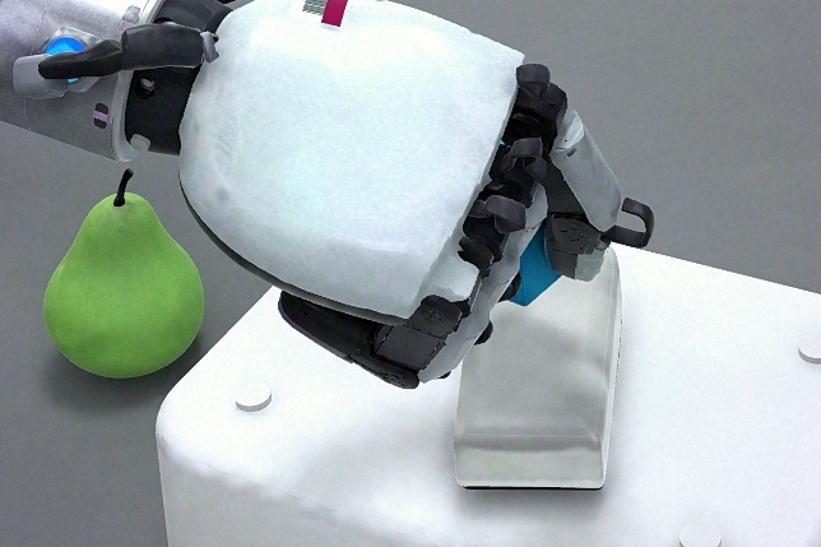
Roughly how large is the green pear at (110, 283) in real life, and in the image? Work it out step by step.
Real size ≈ 7.3 cm
Edge pixels: (77, 233), (165, 365)
Size in the image = sqrt((165 - 77)^2 + (365 - 233)^2) = 159 px
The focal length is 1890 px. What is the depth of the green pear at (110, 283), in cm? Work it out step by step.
Depth = focal length * real size / size in the image = 1890 * 7.3 / 159 = 86.8 cm
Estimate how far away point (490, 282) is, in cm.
55.2
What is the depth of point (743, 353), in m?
0.712
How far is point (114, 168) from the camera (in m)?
1.031
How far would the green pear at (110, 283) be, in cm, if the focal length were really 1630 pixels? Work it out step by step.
Depth = focal length * real size / size in the image = 1630 * 7.3 / 159 = 74.8 cm
